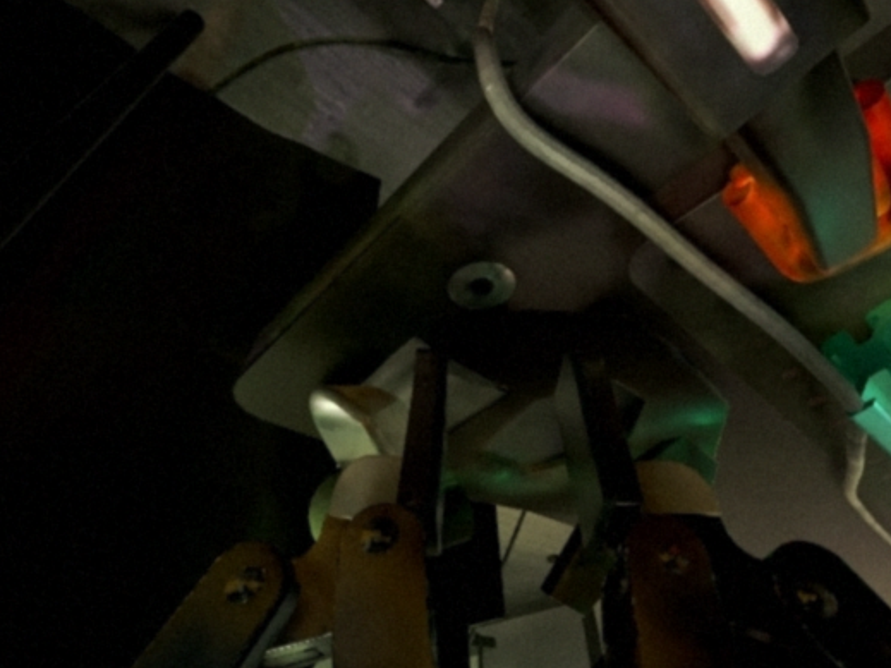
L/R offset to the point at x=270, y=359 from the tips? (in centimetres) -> 7.5 cm left
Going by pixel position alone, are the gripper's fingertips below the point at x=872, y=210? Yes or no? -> yes
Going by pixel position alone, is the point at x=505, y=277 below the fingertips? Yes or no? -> no
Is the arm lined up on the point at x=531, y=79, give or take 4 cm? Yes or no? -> no
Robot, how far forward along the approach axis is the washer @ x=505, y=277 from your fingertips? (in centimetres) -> 3.2 cm
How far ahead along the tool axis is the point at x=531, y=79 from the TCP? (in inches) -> 1.3 in
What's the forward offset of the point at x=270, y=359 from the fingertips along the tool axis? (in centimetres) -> 3.5 cm
